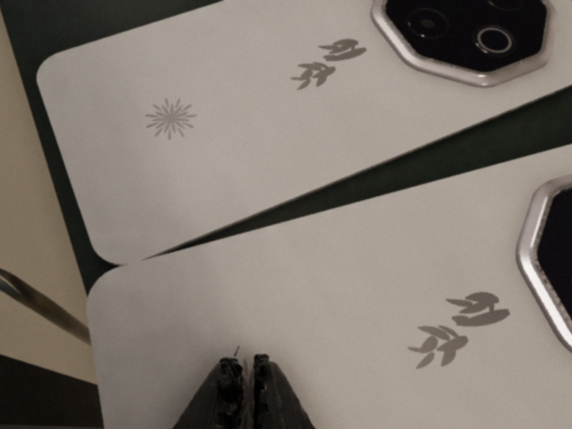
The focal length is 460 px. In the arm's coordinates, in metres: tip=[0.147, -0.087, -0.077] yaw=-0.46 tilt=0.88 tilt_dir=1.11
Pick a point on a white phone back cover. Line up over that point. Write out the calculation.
White phone back cover: at (253, 70)
Where the gripper would land: (246, 384)
Gap right in the image ≈ -0.001 m
Gap up in the image ≈ 0.090 m
Image right, in the arm's axes = (cos(yaw), sin(yaw)) = (cos(-0.46), sin(-0.46)) = (0.896, -0.444)
Image up, in the arm's axes = (-sin(yaw), cos(yaw)) = (0.444, 0.896)
Move = gap right × image right + gap up × image up = -0.001 × (0.896, -0.444) + 0.090 × (0.444, 0.896) = (0.039, 0.081) m
Target = tip + move = (0.147, -0.087) + (0.039, 0.081) = (0.186, -0.006) m
Length of the move = √(0.039² + 0.081²) = 0.090 m
Lined up already (within 0.02 m)? 0.090 ≥ 0.02, so no
